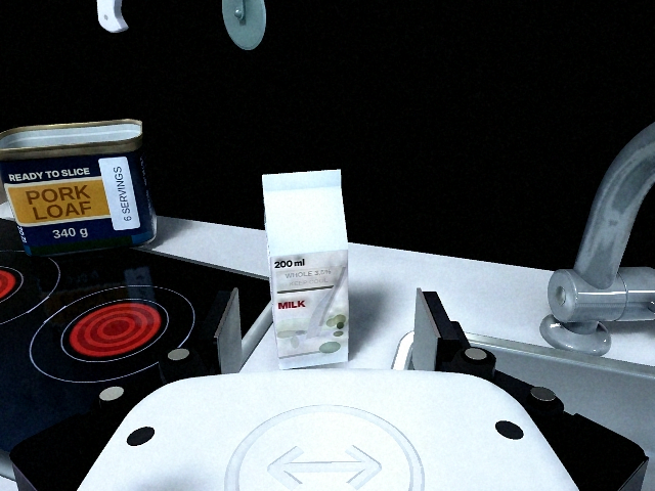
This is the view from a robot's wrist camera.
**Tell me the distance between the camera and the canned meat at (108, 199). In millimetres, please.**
around 365 millimeters

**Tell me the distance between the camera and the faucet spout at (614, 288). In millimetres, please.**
around 274 millimeters

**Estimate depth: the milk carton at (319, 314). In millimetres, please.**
around 262 millimeters

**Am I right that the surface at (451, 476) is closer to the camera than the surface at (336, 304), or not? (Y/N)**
Y

